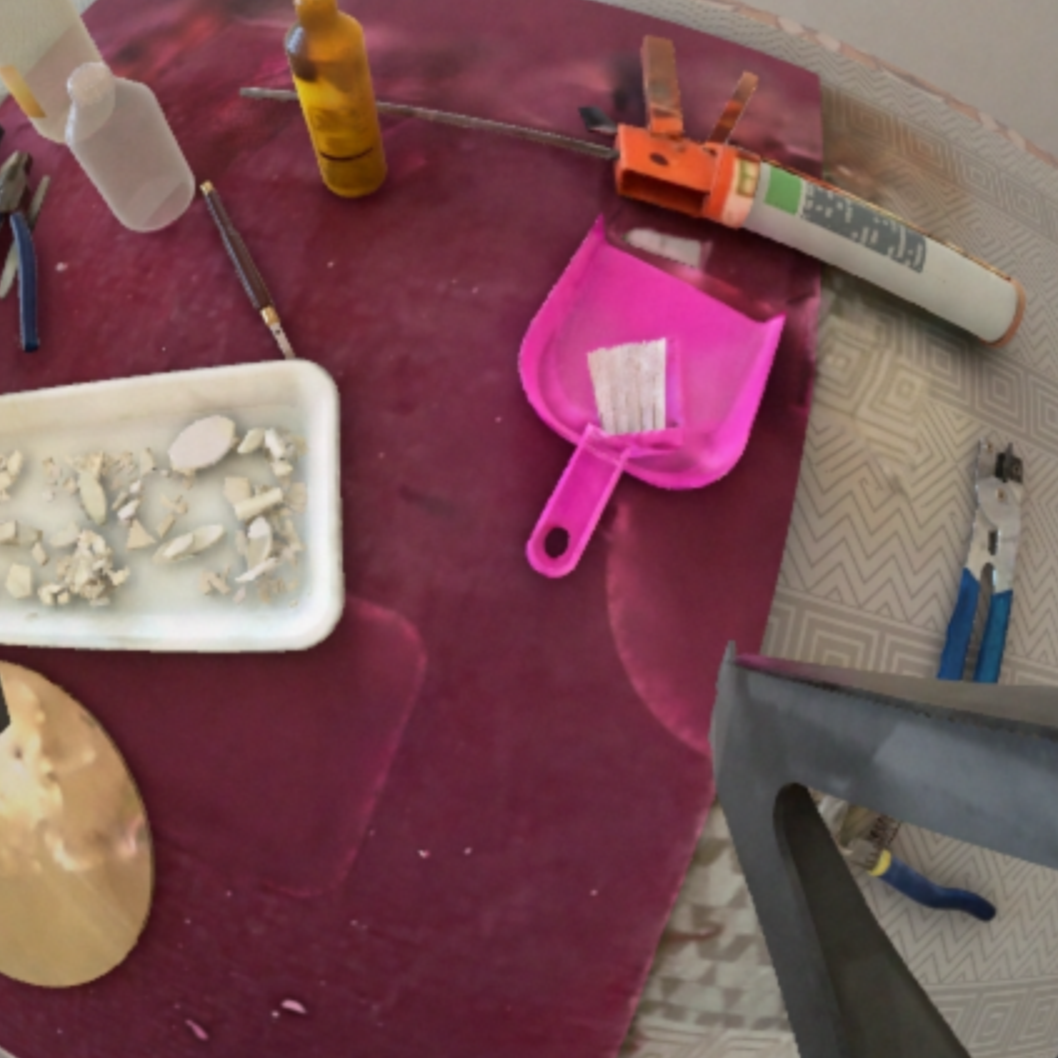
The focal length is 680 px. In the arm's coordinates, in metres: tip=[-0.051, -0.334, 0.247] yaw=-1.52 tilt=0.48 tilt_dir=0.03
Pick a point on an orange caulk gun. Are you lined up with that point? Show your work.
Orange caulk gun: pixel (654, 173)
Where the gripper would land: (428, 677)
Error right in the image ≈ 0.136 m
Error up in the image ≈ 0.295 m
Image right, in the arm's axes = (cos(yaw), sin(yaw)) = (cos(-1.52), sin(-1.52)) = (0.051, -0.999)
Image up, in the arm's axes = (-sin(yaw), cos(yaw)) = (0.999, 0.051)
Move = error right × image right + error up × image up = 0.136 × (0.051, -0.999) + 0.295 × (0.999, 0.051) = (0.302, -0.121) m
Goal = tip + move = (-0.051, -0.334) + (0.302, -0.121) = (0.251, -0.455) m
Distance to move = √(0.302² + (-0.121)²) = 0.325 m
Lined up (within 0.02 m)? 0.325 ≥ 0.02, so no
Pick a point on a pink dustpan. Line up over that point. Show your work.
Pink dustpan: pixel (711, 373)
Where the gripper would land: (428, 677)
Error right in the image ≈ 0.163 m
Error up in the image ≈ 0.168 m
Image right, in the arm's axes = (cos(yaw), sin(yaw)) = (cos(-1.52), sin(-1.52)) = (0.051, -0.999)
Image up, in the arm's axes = (-sin(yaw), cos(yaw)) = (0.999, 0.051)
Move = error right × image right + error up × image up = 0.163 × (0.051, -0.999) + 0.168 × (0.999, 0.051) = (0.176, -0.154) m
Goal = tip + move = (-0.051, -0.334) + (0.176, -0.154) = (0.125, -0.488) m
Distance to move = √(0.176² + (-0.154)²) = 0.234 m
Already lined up (within 0.02 m)? 0.234 ≥ 0.02, so no
